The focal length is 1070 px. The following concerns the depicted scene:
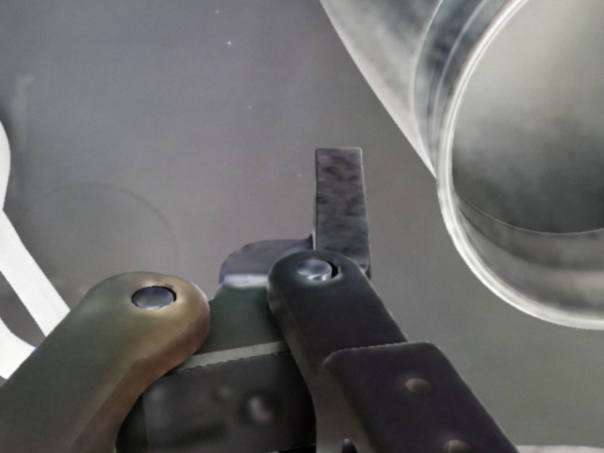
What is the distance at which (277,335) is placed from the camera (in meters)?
0.123

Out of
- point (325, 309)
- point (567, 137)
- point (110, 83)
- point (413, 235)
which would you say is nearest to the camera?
point (325, 309)

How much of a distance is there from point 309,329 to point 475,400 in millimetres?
23

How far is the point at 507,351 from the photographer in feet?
1.668

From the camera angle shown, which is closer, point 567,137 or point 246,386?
point 246,386

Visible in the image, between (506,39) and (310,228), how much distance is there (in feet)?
0.420

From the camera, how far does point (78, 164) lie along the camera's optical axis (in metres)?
0.443

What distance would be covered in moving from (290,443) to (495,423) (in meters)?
0.039

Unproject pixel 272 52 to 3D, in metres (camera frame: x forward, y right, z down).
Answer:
(0.429, -0.012, -0.069)

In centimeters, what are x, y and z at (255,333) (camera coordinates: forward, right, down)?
(12.3, -0.5, 1.2)

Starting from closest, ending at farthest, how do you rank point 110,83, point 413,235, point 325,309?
point 325,309, point 110,83, point 413,235

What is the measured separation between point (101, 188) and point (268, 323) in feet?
1.096

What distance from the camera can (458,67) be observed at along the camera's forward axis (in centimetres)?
20.2

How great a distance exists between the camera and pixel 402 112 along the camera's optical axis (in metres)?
0.247

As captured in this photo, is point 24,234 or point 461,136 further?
point 24,234

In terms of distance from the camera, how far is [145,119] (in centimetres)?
43.7

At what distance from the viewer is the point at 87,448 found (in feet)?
0.323

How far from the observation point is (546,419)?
53.0cm

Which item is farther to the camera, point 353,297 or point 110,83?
point 110,83

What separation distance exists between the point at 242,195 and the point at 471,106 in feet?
0.457

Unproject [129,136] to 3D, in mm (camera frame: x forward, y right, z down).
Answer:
(439, -70, -37)

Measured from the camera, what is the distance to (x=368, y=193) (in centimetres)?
46.2

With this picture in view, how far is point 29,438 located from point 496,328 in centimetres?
42.2
